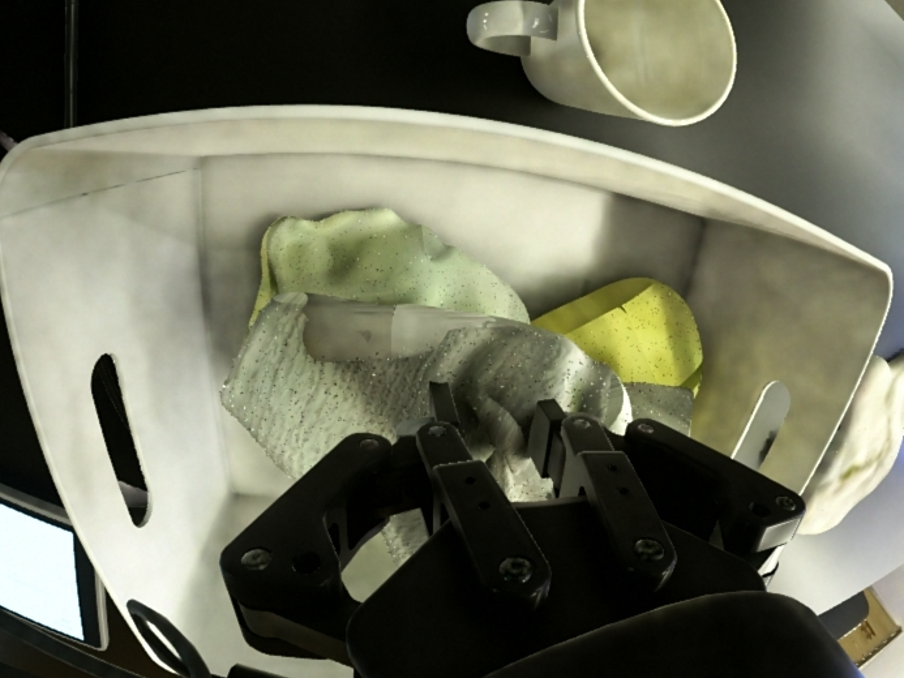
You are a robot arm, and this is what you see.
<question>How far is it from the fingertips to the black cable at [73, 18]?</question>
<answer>approx 314 mm</answer>
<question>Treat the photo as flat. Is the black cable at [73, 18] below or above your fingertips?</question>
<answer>above</answer>
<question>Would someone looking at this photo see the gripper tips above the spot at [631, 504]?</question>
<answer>yes</answer>
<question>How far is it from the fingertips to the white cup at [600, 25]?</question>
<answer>approx 230 mm</answer>
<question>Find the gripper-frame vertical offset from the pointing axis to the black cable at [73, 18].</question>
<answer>206 mm up</answer>
